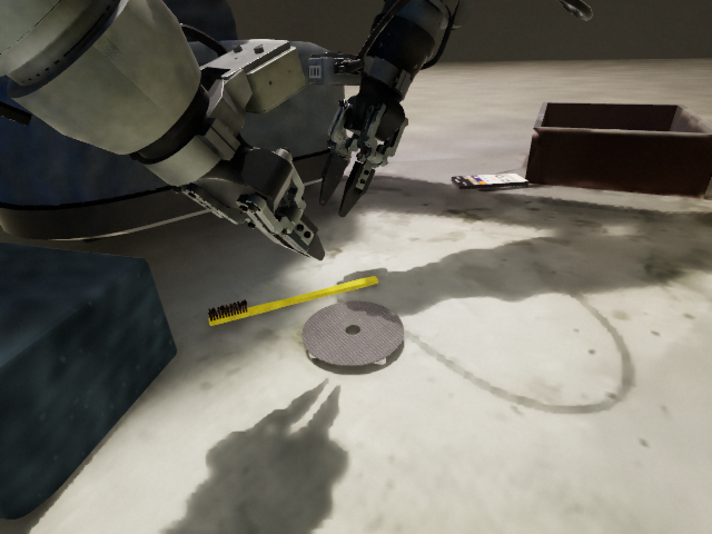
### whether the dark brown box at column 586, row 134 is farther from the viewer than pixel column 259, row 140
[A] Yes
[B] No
[A]

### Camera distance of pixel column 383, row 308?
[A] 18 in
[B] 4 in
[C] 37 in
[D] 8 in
[A]

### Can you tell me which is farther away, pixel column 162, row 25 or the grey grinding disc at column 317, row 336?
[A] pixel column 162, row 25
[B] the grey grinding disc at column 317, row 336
[B]

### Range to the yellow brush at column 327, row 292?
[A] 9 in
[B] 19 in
[B]

